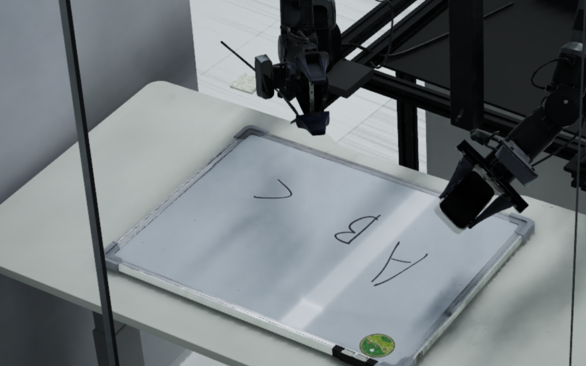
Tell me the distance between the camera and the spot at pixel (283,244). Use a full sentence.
In this image, the depth of the spot at pixel (283,244) is roughly 10 feet.
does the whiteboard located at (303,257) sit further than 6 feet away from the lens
Yes.
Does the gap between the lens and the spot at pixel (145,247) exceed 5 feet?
Yes.
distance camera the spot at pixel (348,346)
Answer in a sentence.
The distance from the camera to the spot at pixel (348,346) comes out to 9 feet.
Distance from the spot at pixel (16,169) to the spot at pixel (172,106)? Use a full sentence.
The distance separating the spot at pixel (172,106) and the spot at pixel (16,169) is roughly 1 foot.
